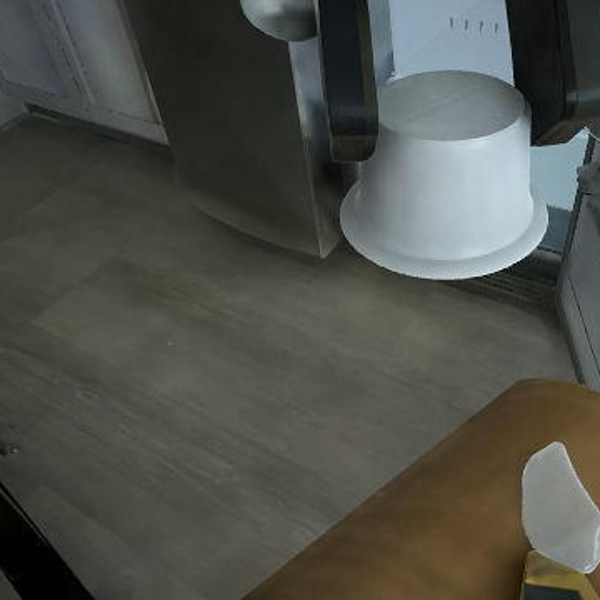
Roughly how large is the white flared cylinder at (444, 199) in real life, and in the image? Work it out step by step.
True size ≈ 3.8 cm
Opposite edges: (444, 70), (444, 279)
Apparent size = 279 - 70 = 209 px
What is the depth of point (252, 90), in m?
1.020
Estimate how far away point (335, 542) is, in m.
0.278
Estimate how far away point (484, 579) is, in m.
0.243
